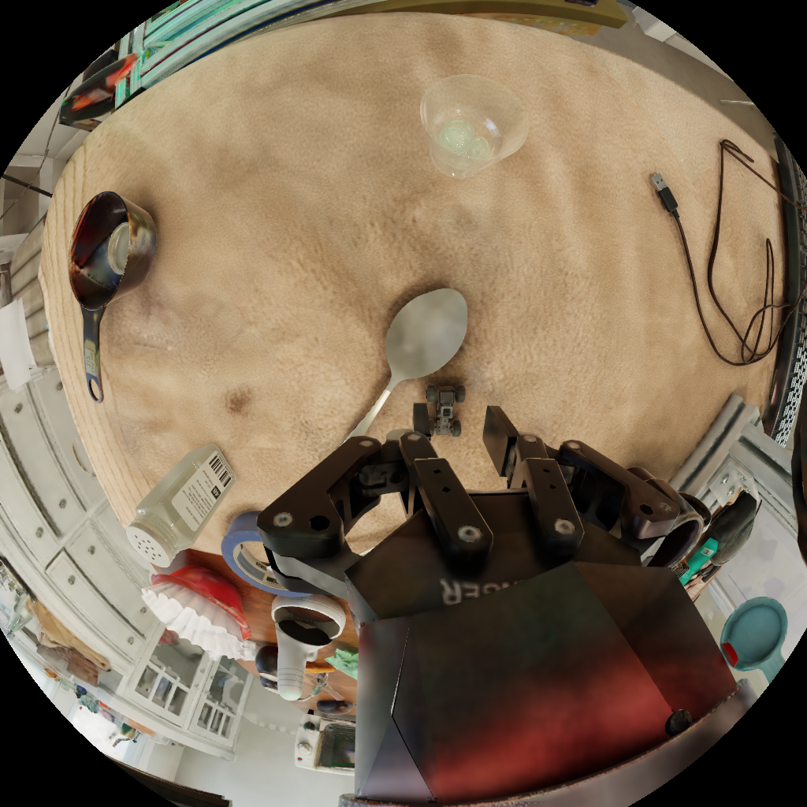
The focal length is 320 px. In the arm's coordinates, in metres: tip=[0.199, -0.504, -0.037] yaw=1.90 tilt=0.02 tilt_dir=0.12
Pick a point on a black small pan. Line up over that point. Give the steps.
Black small pan: at (110, 210)
Where the gripper would land: (446, 396)
Error right in the picture ~ -0.262 m
Error up in the picture ~ 0.146 m
Picture right, in the arm's axes = (cos(yaw), sin(yaw)) = (cos(1.90), sin(1.90)) = (-0.323, 0.946)
Picture up, in the arm's axes = (-sin(yaw), cos(yaw)) = (-0.946, -0.323)
Move = error right * picture right + error up * picture up = -0.262 * (-0.323, 0.946) + 0.146 * (-0.946, -0.323) = (-0.053, -0.295) m
Goal = tip + move = (0.199, -0.504) + (-0.053, -0.295) = (0.146, -0.799) m
Distance to move = sqrt((-0.053)**2 + (-0.295)**2) = 0.300 m
Lined up already (within 0.02 m)? 0.300 >= 0.02, so no
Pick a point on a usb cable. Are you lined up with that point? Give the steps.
Usb cable: at (659, 186)
Where the gripper would land: (446, 396)
Error right in the picture ~ 0.157 m
Error up in the picture ~ 0.178 m
Picture right, in the arm's axes = (cos(yaw), sin(yaw)) = (cos(1.90), sin(1.90)) = (-0.323, 0.946)
Picture up, in the arm's axes = (-sin(yaw), cos(yaw)) = (-0.946, -0.323)
Move = error right * picture right + error up * picture up = 0.157 * (-0.323, 0.946) + 0.178 * (-0.946, -0.323) = (-0.219, 0.091) m
Goal = tip + move = (0.199, -0.504) + (-0.219, 0.091) = (-0.020, -0.413) m
Distance to move = sqrt((-0.219)**2 + 0.091**2) = 0.237 m
Lined up (within 0.02 m)? 0.237 >= 0.02, so no
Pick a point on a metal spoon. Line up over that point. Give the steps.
Metal spoon: at (428, 334)
Where the gripper would land: (446, 396)
Error right in the picture ~ -0.014 m
Error up in the picture ~ 0.037 m
Picture right, in the arm's axes = (cos(yaw), sin(yaw)) = (cos(1.90), sin(1.90)) = (-0.323, 0.946)
Picture up, in the arm's axes = (-sin(yaw), cos(yaw)) = (-0.946, -0.323)
Move = error right * picture right + error up * picture up = -0.014 * (-0.323, 0.946) + 0.037 * (-0.946, -0.323) = (-0.030, -0.025) m
Goal = tip + move = (0.199, -0.504) + (-0.030, -0.025) = (0.169, -0.529) m
Distance to move = sqrt((-0.030)**2 + (-0.025)**2) = 0.039 m
Lined up already (within 0.02 m)? 0.039 >= 0.02, so no
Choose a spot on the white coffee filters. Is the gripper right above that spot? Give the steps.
White coffee filters: at (207, 626)
Where the gripper would land: (446, 396)
Error right in the picture ~ -0.283 m
Error up in the picture ~ -0.344 m
Picture right, in the arm's axes = (cos(yaw), sin(yaw)) = (cos(1.90), sin(1.90)) = (-0.323, 0.946)
Picture up, in the arm's axes = (-sin(yaw), cos(yaw)) = (-0.946, -0.323)
Move = error right * picture right + error up * picture up = -0.283 * (-0.323, 0.946) + (-0.344) * (-0.946, -0.323) = (0.417, -0.157) m
Goal = tip + move = (0.199, -0.504) + (0.417, -0.157) = (0.616, -0.661) m
Distance to move = sqrt(0.417**2 + (-0.157)**2) = 0.446 m
Lined up (within 0.02 m)? 0.446 >= 0.02, so no
